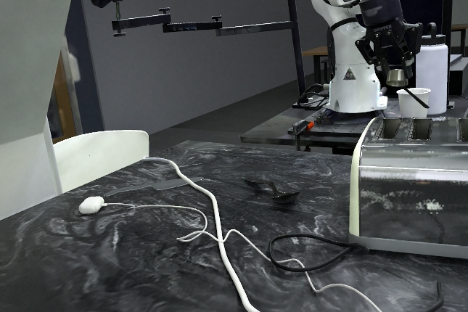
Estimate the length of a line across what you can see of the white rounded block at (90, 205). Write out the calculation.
True size ≈ 5.7 cm
Edge pixels: (80, 212), (102, 198)
Size in pixels = sqrt((102 - 80)^2 + (212 - 198)^2) = 26 px
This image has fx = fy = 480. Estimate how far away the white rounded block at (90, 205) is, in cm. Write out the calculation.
Depth = focal length * true size / size in pixels = 480 * 5.7 / 26 = 105.2 cm
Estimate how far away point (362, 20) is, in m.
1.827
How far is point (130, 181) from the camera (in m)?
1.222
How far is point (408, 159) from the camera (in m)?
0.719
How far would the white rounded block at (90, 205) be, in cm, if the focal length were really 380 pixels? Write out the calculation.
Depth = focal length * true size / size in pixels = 380 * 5.7 / 26 = 83.3 cm
